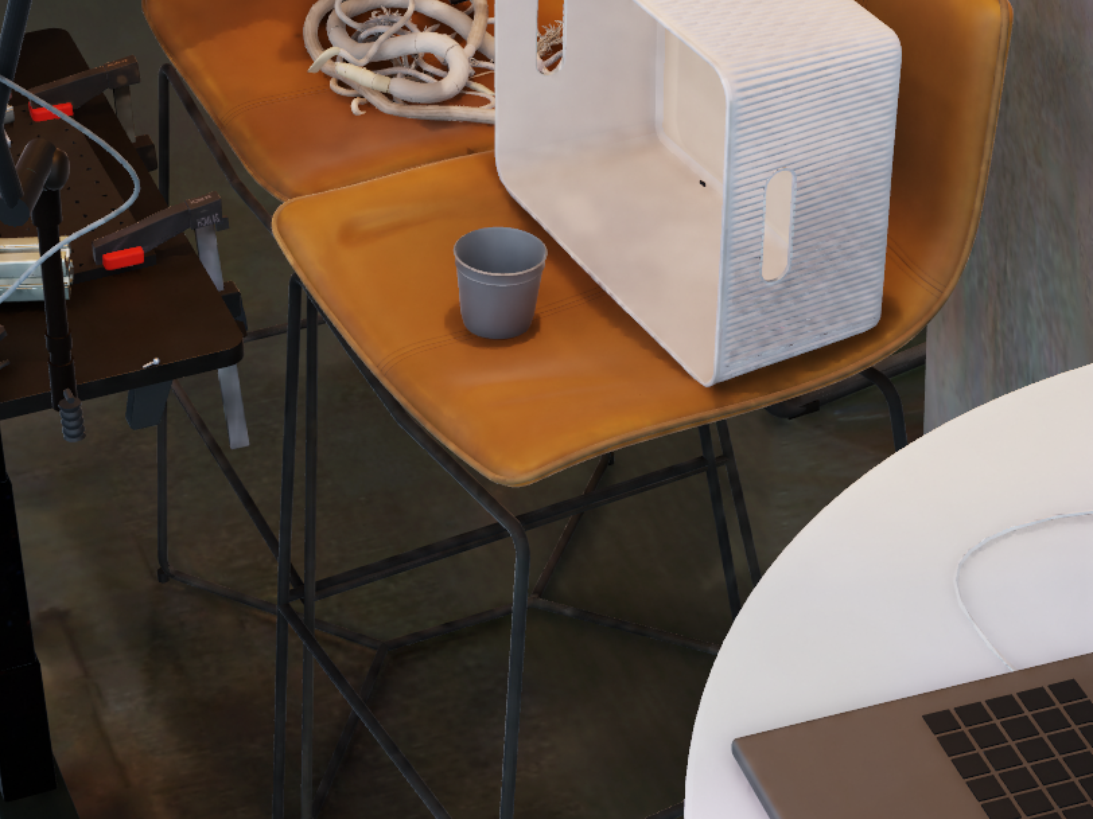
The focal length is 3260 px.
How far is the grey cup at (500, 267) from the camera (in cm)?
277.0
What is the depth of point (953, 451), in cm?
196.7
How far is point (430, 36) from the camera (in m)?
3.050
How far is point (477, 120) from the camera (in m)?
2.950
